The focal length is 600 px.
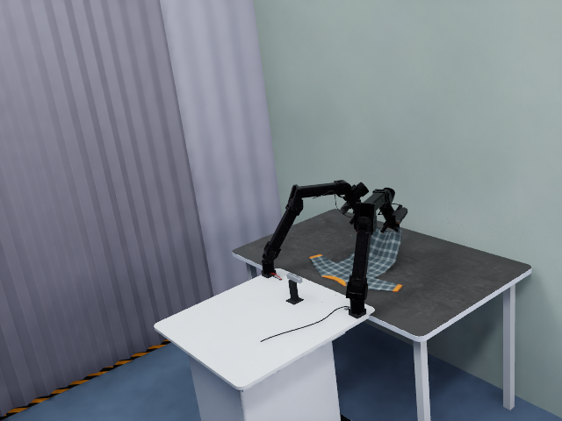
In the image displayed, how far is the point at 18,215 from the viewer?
127.18 inches

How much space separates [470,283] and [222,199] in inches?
73.78

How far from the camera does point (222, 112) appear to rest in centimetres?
387.9

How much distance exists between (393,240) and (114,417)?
1.802 meters

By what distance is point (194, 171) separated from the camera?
3851 millimetres

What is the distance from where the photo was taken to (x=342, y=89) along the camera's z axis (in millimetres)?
3421

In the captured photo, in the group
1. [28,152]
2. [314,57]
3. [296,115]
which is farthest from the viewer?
[296,115]

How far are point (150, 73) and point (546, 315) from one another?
246.6cm

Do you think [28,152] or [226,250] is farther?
[226,250]

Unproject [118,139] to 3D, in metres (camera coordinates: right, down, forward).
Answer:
(-0.936, -0.408, 3.494)

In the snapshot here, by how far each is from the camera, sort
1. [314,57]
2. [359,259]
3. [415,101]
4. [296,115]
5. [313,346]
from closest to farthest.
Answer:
[313,346] → [359,259] → [415,101] → [314,57] → [296,115]

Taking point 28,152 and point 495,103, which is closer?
point 495,103

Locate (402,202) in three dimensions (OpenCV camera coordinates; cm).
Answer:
(66.5, -4.6, 330.6)

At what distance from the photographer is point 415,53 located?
292.7cm

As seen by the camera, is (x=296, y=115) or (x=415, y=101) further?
(x=296, y=115)

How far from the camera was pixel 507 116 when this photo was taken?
103.39 inches

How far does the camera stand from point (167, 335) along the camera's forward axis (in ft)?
8.414

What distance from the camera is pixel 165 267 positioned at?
3.844 metres

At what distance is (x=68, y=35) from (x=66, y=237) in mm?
1105

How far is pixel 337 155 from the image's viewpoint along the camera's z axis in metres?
3.632

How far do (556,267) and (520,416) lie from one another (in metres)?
0.793

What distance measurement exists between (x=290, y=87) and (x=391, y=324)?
189.1cm

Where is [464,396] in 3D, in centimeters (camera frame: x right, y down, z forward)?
(94.8, 95.8, 311.8)
